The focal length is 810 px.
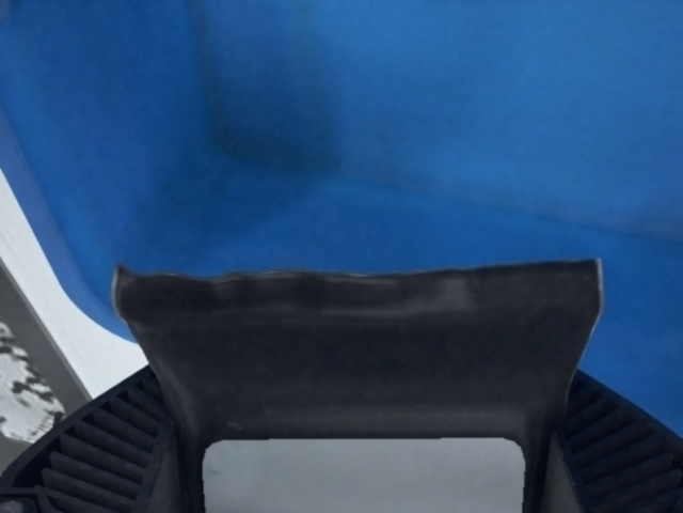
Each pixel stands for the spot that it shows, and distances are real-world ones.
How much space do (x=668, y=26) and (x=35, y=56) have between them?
16.9cm

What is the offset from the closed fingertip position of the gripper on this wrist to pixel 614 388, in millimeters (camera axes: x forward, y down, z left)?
(75, 16, -80)

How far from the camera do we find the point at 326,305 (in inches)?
5.41

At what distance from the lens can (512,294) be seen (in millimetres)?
138

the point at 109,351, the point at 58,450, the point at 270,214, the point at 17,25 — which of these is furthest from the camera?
the point at 109,351

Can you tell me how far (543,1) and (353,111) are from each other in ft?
0.248

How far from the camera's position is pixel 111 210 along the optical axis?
0.862 feet

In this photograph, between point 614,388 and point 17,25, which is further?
point 614,388

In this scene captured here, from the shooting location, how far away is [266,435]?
0.440 ft

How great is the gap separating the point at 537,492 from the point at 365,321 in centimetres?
4.2

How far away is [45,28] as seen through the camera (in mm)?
213

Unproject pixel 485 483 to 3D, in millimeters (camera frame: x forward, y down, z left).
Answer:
(136, 38, -24)

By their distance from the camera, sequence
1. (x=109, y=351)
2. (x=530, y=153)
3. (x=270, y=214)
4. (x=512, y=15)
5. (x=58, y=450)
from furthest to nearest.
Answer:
(x=109, y=351), (x=270, y=214), (x=530, y=153), (x=512, y=15), (x=58, y=450)

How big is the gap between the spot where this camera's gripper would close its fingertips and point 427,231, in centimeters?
11.7

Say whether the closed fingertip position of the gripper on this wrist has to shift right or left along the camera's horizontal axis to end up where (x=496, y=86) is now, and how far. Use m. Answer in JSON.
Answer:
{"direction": "right", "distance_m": 0.044}

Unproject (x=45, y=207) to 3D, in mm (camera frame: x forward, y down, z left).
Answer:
(237, -14, 87)

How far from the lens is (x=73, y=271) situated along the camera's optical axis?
258 mm

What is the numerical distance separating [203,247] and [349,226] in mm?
52

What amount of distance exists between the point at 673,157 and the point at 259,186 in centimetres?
14.1

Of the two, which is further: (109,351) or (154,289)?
(109,351)

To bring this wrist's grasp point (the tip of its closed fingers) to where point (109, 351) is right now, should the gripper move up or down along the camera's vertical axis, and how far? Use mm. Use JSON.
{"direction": "down", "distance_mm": 31}

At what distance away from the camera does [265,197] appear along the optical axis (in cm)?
29.4

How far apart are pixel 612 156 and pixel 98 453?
0.186 m

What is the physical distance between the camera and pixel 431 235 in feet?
0.916

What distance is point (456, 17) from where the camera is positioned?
0.772 feet

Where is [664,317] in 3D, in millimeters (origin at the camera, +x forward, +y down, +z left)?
(255, 19, -102)

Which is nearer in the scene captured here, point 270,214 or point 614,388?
point 614,388
